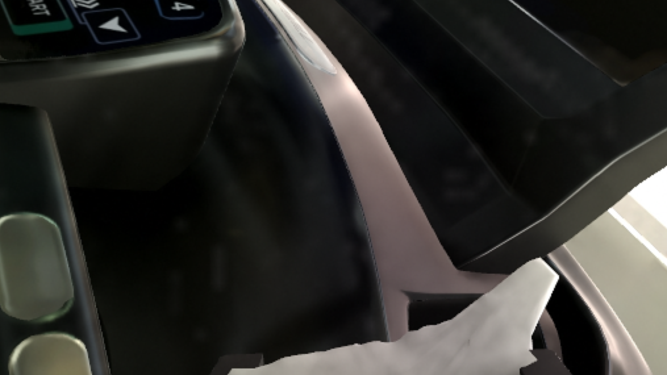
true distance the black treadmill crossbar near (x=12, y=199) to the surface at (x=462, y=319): 21.6 cm.
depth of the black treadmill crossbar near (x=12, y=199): 26.0 cm.
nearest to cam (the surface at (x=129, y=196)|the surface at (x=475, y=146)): The surface at (x=129, y=196).
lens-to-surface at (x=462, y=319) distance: 10.6 cm.
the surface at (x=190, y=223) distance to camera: 36.6 cm.
